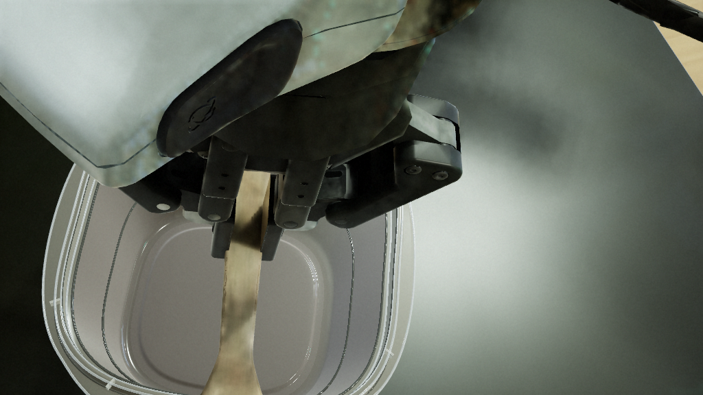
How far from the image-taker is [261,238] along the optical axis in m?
0.34

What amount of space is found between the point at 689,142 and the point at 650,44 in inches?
3.17

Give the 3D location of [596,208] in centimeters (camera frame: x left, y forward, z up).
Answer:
(-15.1, 52.2, -0.7)

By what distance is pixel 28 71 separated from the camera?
0.14m

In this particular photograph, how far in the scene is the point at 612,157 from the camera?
54.2 cm

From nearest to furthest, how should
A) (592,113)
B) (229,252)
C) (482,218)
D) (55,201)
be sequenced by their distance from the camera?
1. (229,252)
2. (55,201)
3. (482,218)
4. (592,113)

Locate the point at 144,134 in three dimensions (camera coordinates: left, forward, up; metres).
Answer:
(0.034, 0.140, 0.010)

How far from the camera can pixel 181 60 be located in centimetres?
13.8

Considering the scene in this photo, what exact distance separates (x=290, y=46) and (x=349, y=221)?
0.17m

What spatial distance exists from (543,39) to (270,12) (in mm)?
468

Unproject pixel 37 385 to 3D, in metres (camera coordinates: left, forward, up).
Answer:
(0.153, 0.414, -0.092)

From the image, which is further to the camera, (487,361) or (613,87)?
(613,87)

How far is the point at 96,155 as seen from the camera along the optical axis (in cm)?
13.8

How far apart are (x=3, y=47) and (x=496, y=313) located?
1.231ft

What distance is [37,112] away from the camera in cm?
14.1

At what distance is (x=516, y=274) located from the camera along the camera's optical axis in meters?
0.49

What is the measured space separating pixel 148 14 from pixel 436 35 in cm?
6.8

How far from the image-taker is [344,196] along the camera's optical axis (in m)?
0.31

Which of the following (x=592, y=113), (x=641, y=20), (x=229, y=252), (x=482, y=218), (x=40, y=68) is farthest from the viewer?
(x=641, y=20)

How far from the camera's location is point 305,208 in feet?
0.99

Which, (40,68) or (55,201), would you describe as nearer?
(40,68)

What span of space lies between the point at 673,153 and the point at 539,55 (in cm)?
10.8

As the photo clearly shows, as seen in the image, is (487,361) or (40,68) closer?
(40,68)
